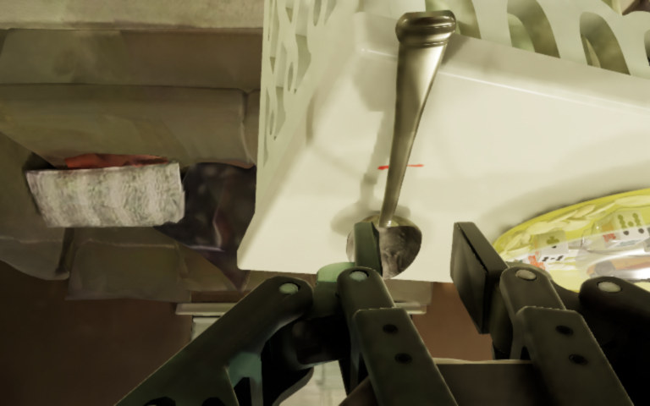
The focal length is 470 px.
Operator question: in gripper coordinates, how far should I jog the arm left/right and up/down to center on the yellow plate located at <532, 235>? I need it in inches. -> 3.1 right, then 1.1 down
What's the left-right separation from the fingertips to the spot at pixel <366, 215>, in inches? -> 0.4 left
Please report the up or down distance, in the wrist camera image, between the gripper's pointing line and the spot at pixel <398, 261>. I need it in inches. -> 2.2 down
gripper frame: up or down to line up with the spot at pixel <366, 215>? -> down
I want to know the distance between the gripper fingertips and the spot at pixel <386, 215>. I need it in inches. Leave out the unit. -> 1.8
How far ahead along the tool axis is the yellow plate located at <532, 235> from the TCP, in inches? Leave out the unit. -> 2.9
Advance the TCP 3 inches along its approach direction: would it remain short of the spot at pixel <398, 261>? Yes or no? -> yes
